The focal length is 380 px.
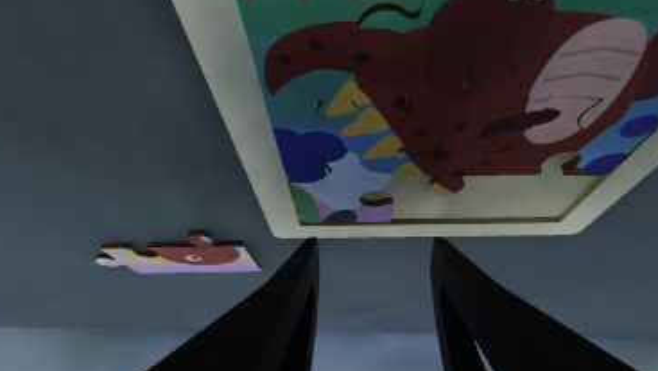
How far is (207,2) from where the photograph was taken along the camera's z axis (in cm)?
6.3

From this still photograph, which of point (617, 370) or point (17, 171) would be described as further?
point (17, 171)

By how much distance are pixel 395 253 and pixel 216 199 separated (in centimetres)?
8.0

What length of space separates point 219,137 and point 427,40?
0.058 m

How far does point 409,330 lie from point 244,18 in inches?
11.40

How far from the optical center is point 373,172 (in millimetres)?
102

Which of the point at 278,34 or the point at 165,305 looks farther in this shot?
the point at 165,305

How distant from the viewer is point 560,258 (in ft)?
0.552

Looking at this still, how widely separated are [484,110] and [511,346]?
0.048 meters

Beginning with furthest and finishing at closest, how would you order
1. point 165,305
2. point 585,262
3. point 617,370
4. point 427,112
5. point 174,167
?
1. point 165,305
2. point 585,262
3. point 174,167
4. point 427,112
5. point 617,370

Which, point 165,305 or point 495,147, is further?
point 165,305

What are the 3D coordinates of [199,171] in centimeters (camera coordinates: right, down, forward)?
(-3.8, -0.4, 11.4)

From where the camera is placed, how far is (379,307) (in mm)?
242

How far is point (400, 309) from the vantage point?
0.246 meters

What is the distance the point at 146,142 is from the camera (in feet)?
0.340

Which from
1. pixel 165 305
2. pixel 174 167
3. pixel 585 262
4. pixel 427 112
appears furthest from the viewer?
pixel 165 305

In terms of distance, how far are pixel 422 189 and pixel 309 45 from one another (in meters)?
0.061

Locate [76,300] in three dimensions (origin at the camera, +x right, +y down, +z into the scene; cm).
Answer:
(-15.1, 6.9, 23.4)

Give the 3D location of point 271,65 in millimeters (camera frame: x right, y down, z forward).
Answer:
(-11, -23, 73)

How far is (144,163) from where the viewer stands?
0.368ft

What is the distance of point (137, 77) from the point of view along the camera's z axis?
85 millimetres

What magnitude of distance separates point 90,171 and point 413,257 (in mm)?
126

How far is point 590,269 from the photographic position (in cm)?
17.9
